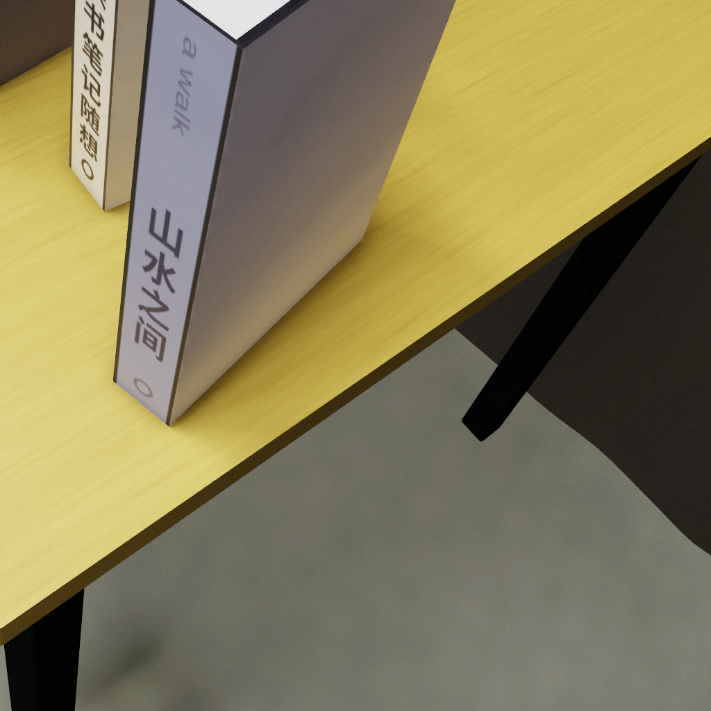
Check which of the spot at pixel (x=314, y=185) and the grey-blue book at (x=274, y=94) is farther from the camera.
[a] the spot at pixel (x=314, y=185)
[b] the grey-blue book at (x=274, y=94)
[a] the spot at pixel (x=314, y=185)
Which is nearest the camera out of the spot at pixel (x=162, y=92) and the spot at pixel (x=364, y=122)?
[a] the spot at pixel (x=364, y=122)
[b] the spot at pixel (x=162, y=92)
[b] the spot at pixel (x=162, y=92)
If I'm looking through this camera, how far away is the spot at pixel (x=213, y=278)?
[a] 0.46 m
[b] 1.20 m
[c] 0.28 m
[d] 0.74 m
[a] 0.46 m
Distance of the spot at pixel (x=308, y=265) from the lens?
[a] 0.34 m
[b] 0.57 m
[b] 0.57 m
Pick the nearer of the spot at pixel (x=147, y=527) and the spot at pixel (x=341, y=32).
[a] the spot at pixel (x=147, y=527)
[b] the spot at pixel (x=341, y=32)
[b] the spot at pixel (x=341, y=32)
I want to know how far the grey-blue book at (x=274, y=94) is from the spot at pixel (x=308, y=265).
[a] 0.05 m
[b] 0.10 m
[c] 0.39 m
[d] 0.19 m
[d] 0.19 m
